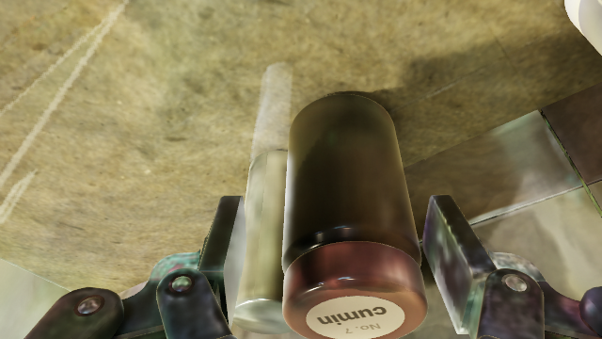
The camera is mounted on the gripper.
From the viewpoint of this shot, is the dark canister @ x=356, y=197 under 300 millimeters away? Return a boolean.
True
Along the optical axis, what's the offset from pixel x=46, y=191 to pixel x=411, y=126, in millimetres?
-36 millimeters
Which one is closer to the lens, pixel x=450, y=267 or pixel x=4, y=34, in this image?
Pixel x=450, y=267
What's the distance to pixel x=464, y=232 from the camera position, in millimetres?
117 millimeters
